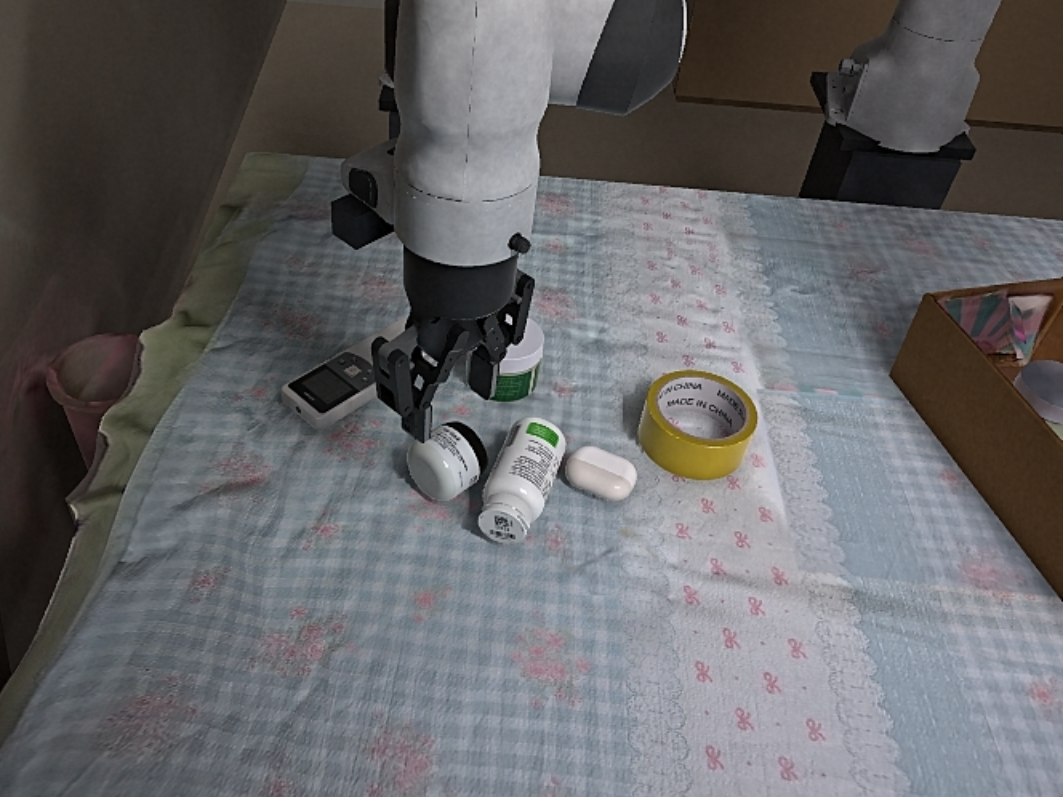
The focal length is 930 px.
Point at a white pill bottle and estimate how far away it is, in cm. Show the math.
Position in the image: (541, 442)
Edges: (498, 454), (554, 478)
Apparent size = √((554 − 498)² + (478 − 454)²) = 61 px
True size ≈ 4.9 cm
Depth = focal length × true size ÷ apparent size = 930 × 4.9 ÷ 61 = 74.7 cm
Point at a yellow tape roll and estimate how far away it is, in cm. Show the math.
Position in the image: (693, 396)
Edges: (643, 410), (750, 439)
Apparent size = √((750 − 643)² + (439 − 410)²) = 111 px
True size ≈ 8.9 cm
Depth = focal length × true size ÷ apparent size = 930 × 8.9 ÷ 111 = 74.6 cm
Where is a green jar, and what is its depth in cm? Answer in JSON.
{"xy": [508, 389], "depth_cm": 82.3}
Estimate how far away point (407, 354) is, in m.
0.615
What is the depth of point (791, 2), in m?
2.188
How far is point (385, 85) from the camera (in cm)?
125.6
